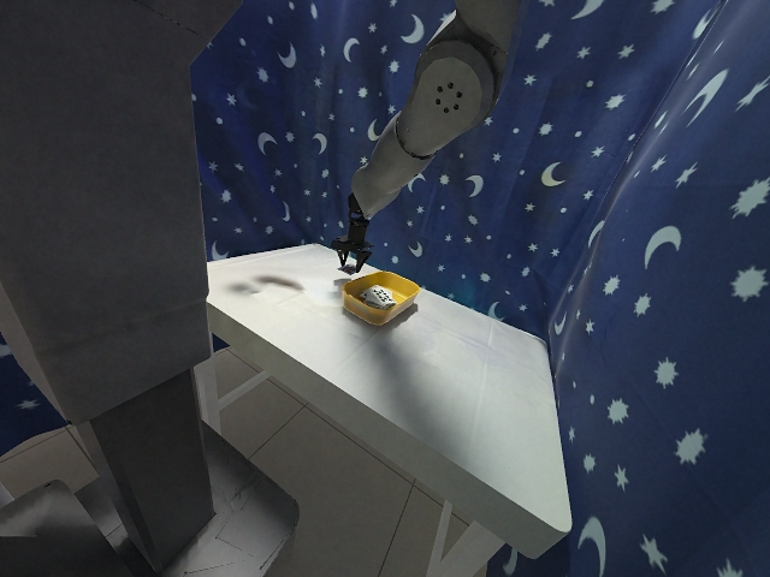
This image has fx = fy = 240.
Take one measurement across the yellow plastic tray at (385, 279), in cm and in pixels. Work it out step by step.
Physical span ≈ 17.9 cm
Opposite edges: (352, 280), (404, 309)
Span in pixels = √((404 - 352)² + (309 - 280)²) = 60 px
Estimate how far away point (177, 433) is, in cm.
43.0
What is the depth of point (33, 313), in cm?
21.4
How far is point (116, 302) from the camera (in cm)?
26.1
